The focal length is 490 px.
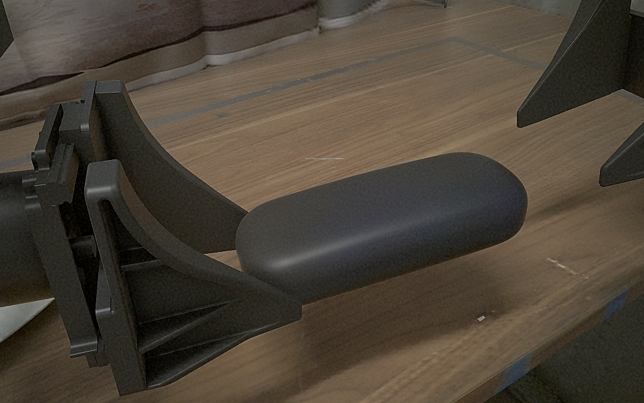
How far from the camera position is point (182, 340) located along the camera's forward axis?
0.221 meters

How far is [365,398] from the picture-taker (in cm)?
28.1

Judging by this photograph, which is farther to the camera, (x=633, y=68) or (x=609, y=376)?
(x=609, y=376)

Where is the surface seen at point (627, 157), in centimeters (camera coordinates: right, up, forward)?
(15.5, 2.2, 24.8)

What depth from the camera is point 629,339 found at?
970 mm

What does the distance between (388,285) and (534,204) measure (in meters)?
0.163

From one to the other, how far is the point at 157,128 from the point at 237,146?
0.386 ft

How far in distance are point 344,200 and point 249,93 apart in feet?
1.430

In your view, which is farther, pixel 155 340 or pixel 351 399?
pixel 351 399

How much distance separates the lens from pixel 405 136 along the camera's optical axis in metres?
0.536

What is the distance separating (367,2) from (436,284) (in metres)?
0.702

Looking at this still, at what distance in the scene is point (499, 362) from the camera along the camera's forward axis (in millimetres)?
296

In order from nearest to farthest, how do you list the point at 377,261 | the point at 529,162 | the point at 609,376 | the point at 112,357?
1. the point at 112,357
2. the point at 377,261
3. the point at 529,162
4. the point at 609,376

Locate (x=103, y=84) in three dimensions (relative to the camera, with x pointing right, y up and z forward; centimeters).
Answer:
(-10.5, 5.6, 23.6)

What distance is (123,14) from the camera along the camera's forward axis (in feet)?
2.004

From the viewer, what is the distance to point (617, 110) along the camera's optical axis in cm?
56.0

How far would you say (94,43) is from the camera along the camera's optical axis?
0.607 meters
